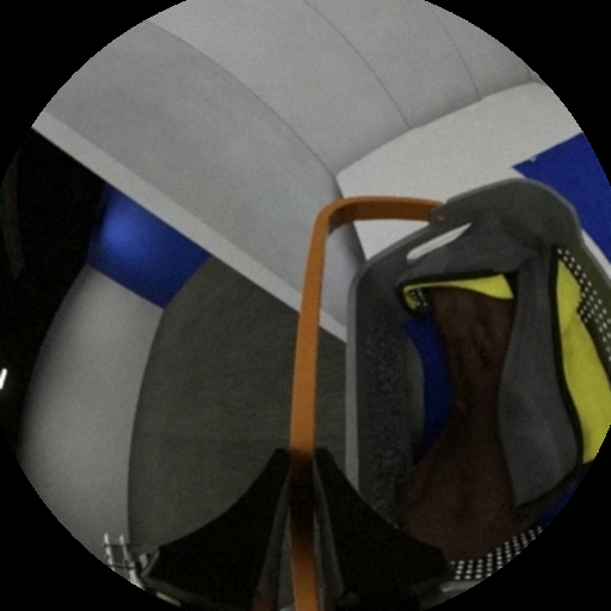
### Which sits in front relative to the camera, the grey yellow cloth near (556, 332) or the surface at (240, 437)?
Looking at the grey yellow cloth near (556, 332) and the surface at (240, 437), what sits nearer the lens is the grey yellow cloth near (556, 332).

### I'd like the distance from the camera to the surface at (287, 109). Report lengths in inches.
The z-distance from the camera to the surface at (287, 109) is 24.1 in.

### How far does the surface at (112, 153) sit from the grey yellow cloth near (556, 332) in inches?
Taking depth into account, the grey yellow cloth near (556, 332) and the surface at (112, 153) are 15.1 in apart.

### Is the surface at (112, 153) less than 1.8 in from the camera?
No.

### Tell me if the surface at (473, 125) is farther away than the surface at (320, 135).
No.

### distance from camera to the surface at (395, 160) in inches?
The camera sees the surface at (395, 160) at a depth of 23.7 in.

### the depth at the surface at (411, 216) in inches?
Measured from the camera, the surface at (411, 216) is 7.9 in away.

